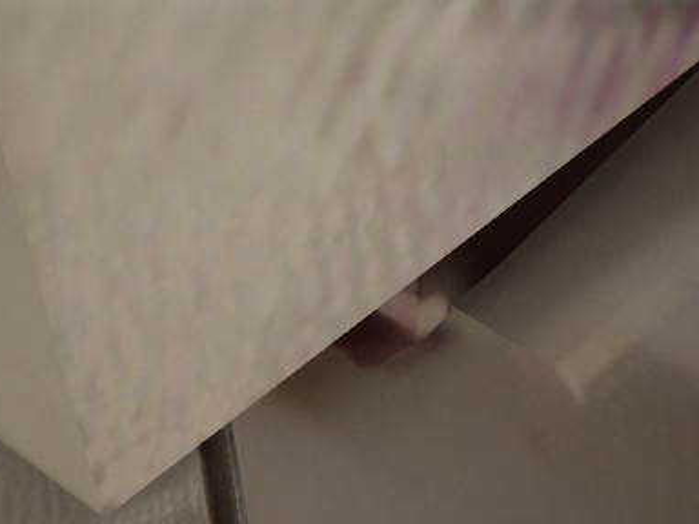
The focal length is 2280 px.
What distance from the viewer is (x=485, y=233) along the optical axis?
35.1cm

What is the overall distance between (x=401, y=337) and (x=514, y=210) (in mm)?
27

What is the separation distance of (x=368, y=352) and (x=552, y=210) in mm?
37

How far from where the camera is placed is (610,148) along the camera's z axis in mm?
367

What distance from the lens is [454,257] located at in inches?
13.66

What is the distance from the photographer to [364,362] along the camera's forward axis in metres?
0.363

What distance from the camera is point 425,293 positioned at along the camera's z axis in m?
0.345

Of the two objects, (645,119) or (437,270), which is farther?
(645,119)

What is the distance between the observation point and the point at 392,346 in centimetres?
35.4

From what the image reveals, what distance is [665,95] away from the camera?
0.373m

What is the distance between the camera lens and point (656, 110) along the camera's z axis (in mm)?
373

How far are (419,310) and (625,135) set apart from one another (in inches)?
1.95

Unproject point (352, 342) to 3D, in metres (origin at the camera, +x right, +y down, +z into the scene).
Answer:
(0.000, 0.013, 0.363)

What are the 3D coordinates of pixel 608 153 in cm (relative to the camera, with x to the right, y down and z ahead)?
(4.2, -1.7, 36.7)

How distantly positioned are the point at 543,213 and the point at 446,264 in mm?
22

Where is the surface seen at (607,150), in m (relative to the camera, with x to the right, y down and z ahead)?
(0.041, -0.018, 0.366)

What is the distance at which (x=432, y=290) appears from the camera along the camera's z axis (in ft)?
1.135
